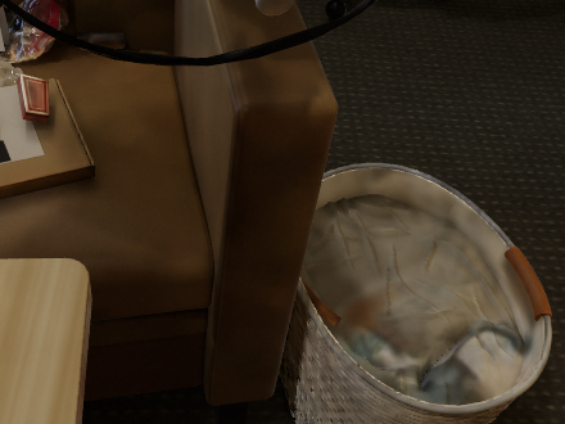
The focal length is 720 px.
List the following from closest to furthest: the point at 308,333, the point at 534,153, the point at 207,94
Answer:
the point at 207,94
the point at 308,333
the point at 534,153

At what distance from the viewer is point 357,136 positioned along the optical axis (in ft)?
5.59

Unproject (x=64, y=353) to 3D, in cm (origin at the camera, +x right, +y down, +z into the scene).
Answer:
(-12.5, 8.1, 41.6)

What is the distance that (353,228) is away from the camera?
3.719ft

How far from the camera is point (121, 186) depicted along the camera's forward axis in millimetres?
887

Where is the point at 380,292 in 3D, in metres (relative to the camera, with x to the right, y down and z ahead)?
(0.140, 0.114, 1.046)

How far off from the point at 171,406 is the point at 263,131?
0.67 metres

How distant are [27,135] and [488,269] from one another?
695mm

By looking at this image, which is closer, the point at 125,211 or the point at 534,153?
the point at 125,211

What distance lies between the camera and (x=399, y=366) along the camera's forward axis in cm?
97.4

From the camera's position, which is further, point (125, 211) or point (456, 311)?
point (456, 311)

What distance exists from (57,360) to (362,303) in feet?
2.20

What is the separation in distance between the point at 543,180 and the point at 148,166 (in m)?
1.08

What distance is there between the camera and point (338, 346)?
92.4 centimetres

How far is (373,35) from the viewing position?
201.0cm

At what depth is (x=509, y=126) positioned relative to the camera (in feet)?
5.89

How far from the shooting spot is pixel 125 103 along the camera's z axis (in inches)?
39.88
